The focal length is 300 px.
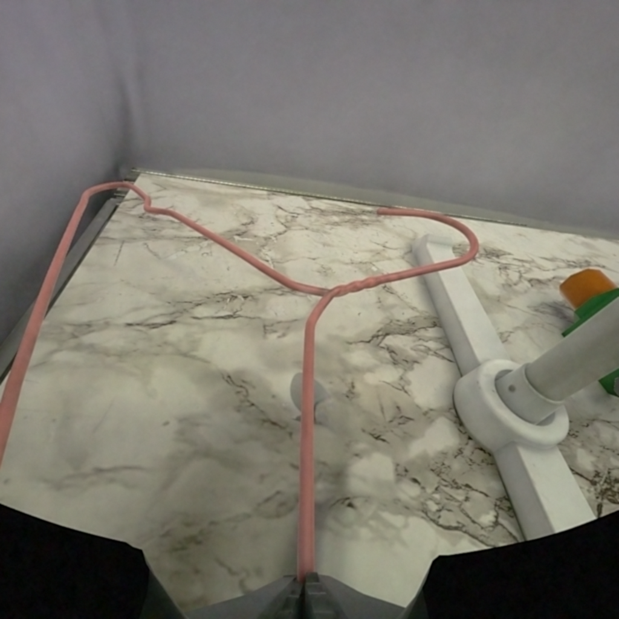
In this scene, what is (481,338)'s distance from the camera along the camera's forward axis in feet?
0.739

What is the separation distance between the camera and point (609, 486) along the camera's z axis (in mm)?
187

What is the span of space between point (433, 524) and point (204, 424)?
13.1cm

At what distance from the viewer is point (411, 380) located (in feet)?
0.695

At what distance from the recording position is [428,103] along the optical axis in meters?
0.344

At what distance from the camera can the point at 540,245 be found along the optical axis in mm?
400

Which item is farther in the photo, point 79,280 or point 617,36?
point 617,36

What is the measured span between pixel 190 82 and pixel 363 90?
0.606 feet

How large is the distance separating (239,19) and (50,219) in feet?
0.820

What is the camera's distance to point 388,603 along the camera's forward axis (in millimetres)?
41

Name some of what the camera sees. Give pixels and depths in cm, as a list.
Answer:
- pink wire (8, 407): 9.6 cm

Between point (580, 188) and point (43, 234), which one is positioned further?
point (580, 188)

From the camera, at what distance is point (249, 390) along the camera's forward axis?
18.4 cm

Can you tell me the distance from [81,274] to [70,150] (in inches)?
5.70

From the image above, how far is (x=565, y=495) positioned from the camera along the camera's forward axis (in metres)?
0.156

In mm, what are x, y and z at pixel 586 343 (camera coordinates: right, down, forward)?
(132, 16, 143)

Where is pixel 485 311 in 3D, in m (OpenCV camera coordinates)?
(0.165, 0.001, 0.282)
